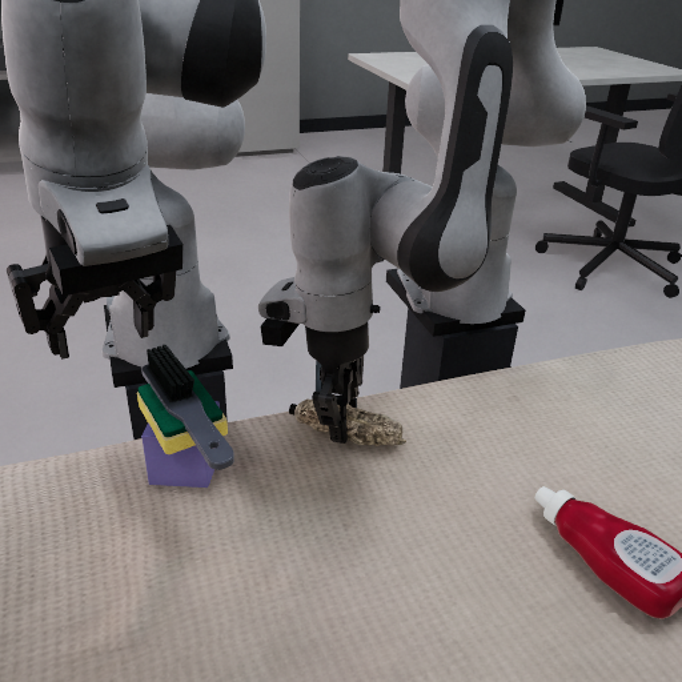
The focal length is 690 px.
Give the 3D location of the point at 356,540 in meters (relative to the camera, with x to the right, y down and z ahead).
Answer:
(0.017, 0.218, 0.751)

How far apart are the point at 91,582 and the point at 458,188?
53.9 cm

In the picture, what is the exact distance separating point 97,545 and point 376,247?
1.444ft

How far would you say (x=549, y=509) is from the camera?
2.492 ft

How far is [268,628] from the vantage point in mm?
655

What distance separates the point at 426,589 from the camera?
69.9cm

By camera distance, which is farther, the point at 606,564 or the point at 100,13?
the point at 606,564

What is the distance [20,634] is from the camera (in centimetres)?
64.0

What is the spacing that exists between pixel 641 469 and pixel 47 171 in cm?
75.4

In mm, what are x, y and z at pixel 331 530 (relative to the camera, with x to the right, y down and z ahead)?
(-11, 210, 761)

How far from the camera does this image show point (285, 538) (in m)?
0.749

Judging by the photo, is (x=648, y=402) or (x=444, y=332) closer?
(x=648, y=402)

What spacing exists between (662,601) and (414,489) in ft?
0.928

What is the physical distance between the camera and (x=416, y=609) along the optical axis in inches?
26.73

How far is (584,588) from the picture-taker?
0.708 meters

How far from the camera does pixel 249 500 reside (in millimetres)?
795

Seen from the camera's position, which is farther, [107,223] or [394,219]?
[394,219]
